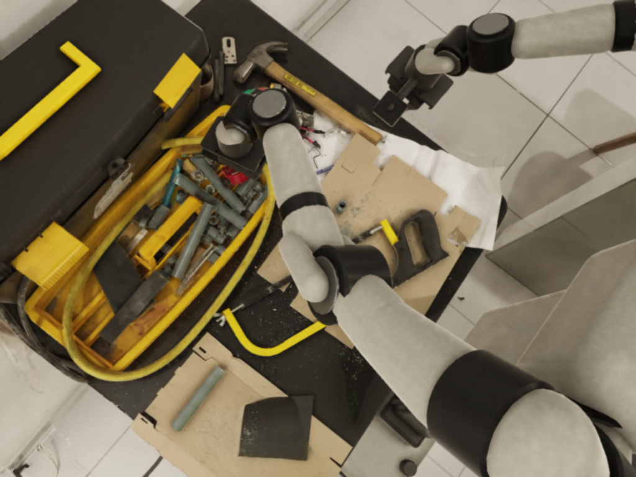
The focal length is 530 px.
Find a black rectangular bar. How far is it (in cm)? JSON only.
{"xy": [118, 327], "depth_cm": 86.4}
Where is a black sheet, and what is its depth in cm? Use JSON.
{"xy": [273, 431], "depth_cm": 89.9}
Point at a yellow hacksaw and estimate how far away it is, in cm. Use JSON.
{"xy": [427, 228], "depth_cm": 102.5}
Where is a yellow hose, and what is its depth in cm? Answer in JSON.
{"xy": [154, 189], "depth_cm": 94.8}
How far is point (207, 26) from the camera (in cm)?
108.5
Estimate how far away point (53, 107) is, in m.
0.722
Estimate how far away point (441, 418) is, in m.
0.409
